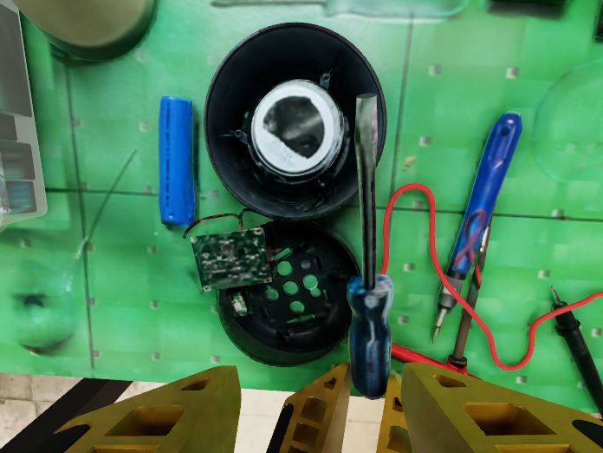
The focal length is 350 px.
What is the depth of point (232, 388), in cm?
8.8
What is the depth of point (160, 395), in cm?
7.4
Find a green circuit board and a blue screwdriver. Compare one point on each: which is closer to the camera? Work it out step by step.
Green circuit board: pixel (225, 260), depth: about 22.1 cm
Blue screwdriver: pixel (372, 367), depth: about 16.0 cm
Depths: 16.0 < 22.1
Closer to the camera: blue screwdriver
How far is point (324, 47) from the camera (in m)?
0.186
